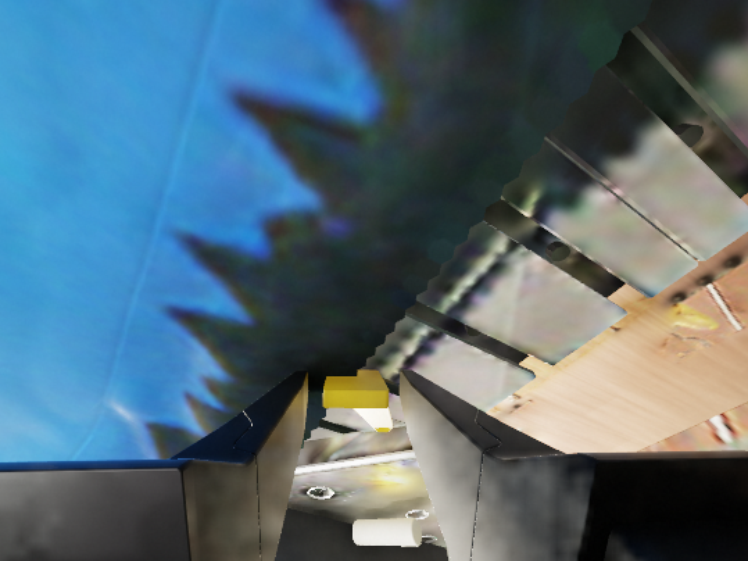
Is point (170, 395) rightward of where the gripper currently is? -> no
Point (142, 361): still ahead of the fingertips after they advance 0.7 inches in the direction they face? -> no
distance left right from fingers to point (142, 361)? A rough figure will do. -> left by 3 inches
